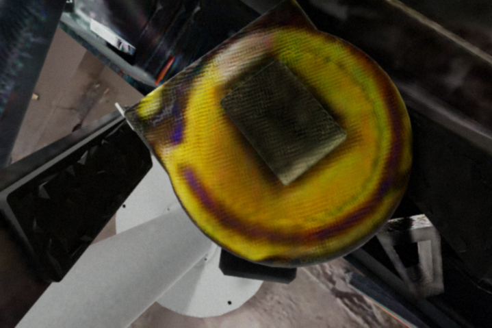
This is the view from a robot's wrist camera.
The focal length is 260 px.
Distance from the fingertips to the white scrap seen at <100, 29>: 12 centimeters.
